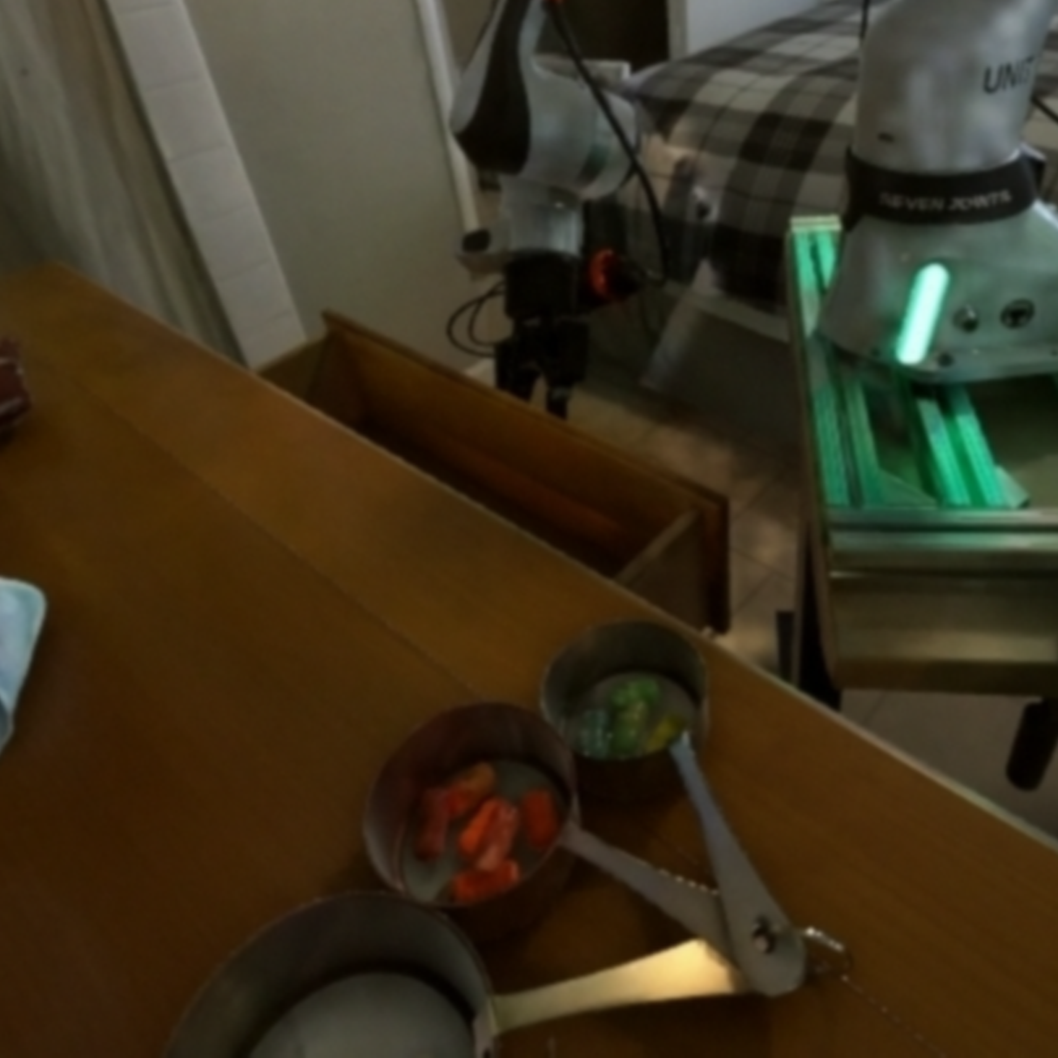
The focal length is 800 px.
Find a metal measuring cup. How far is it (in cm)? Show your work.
Pixel: (390, 952)
Edges: (440, 710), (511, 1030)
Apparent size = √((511 − 440)² + (1030 − 710)²) = 328 px
True size ≈ 10.8 cm
Depth = focal length × true size / apparent size = 800 × 10.8 / 328 = 26.3 cm
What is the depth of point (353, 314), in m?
1.75
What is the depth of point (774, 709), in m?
0.32
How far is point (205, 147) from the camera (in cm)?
139.3
